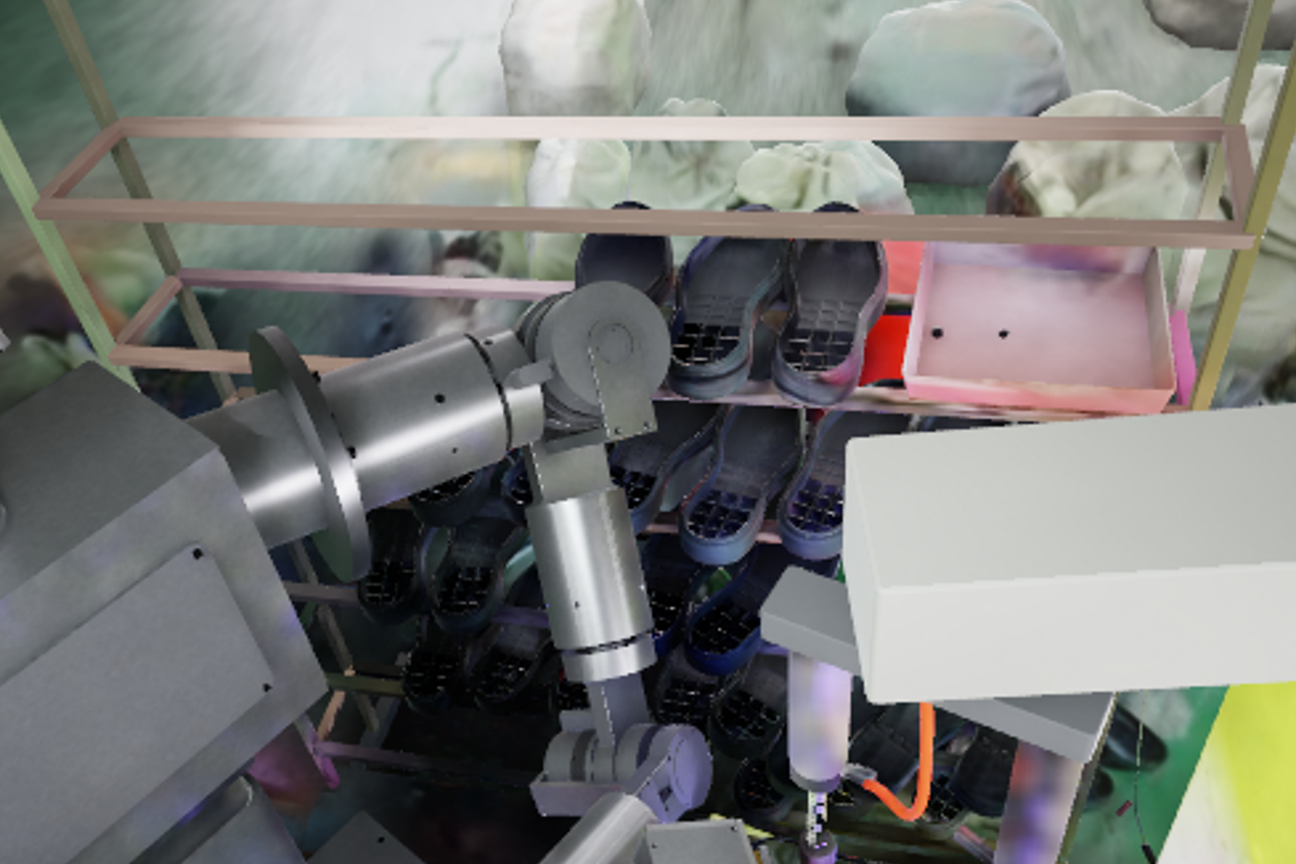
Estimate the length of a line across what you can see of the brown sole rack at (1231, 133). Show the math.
Actual size ≈ 121.5 cm
Edges: (10, 190), (1276, 190)
Size in the image = 1276 - 10 = 1266 px
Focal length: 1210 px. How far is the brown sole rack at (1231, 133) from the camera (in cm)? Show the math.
Depth = focal length × actual size / size in the image = 1210 × 121.5 / 1266 = 116.1 cm
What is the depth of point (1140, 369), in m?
1.157
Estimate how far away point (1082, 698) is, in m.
0.733
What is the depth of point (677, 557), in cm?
162.3
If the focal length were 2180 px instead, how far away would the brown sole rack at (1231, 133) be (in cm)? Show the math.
Depth = focal length × actual size / size in the image = 2180 × 121.5 / 1266 = 209.2 cm
